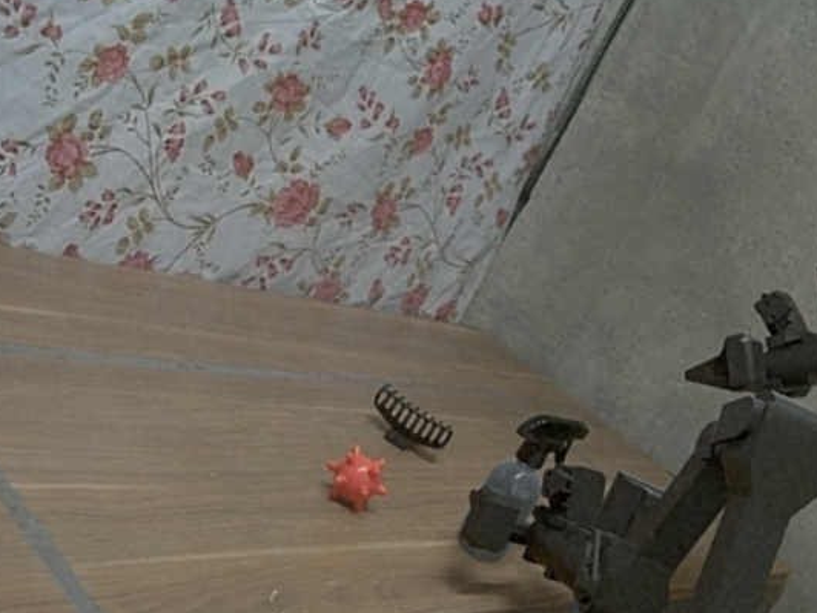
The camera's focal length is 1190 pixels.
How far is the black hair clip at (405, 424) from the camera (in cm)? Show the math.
Actual size ≈ 10.6 cm
Endpoints: (374, 402), (440, 448)
Apparent size = √((440 - 374)² + (448 - 402)²) = 80 px
Distance from the camera = focal length · actual size / apparent size = 1190 · 10.6 / 80 = 157.7 cm
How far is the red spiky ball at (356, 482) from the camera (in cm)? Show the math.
Actual size ≈ 7.1 cm
Endpoints: (355, 445), (358, 511)
Apparent size = √((358 - 355)² + (511 - 445)²) = 66 px
Distance from the camera = focal length · actual size / apparent size = 1190 · 7.1 / 66 = 128.0 cm
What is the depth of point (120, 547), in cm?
100.7
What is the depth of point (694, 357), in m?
2.01
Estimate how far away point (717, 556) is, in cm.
91.9
